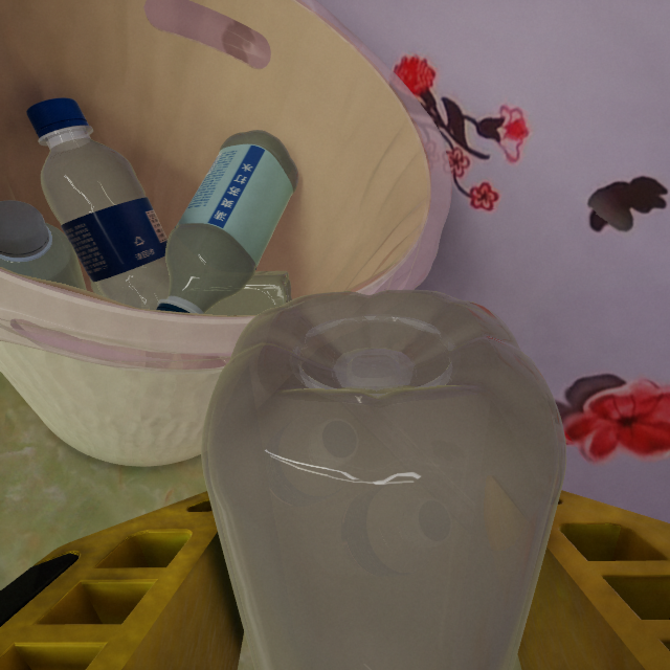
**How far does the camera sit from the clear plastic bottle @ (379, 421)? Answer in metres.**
about 0.048 metres

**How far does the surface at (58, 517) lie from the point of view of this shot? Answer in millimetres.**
about 334 millimetres

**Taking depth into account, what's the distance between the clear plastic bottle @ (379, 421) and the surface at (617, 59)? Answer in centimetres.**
about 28.4 centimetres

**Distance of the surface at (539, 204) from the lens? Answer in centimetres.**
about 29.0 centimetres

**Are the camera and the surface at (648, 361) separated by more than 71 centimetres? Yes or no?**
no

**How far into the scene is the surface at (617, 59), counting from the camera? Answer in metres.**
about 0.228 metres

